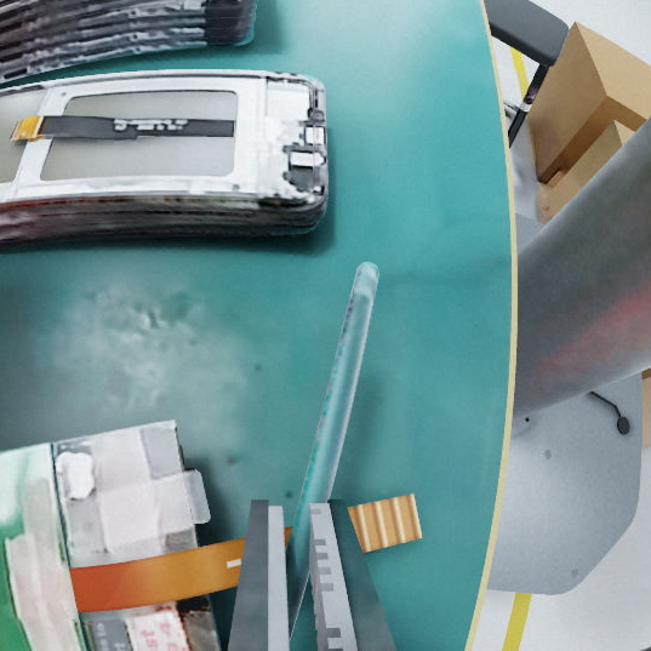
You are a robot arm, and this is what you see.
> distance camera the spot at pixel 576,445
Around 58.4 centimetres.
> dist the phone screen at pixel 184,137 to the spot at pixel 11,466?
approx 12.9 centimetres
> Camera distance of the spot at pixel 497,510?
I'd estimate 15.1 centimetres.
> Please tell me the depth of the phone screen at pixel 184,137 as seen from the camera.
I'd say 16.2 centimetres.
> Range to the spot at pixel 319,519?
Estimated at 8.4 centimetres.
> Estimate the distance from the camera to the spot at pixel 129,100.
Approximately 16.7 centimetres.
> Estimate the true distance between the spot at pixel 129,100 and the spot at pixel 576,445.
65.8 centimetres
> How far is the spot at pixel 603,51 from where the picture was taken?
105.6 centimetres.
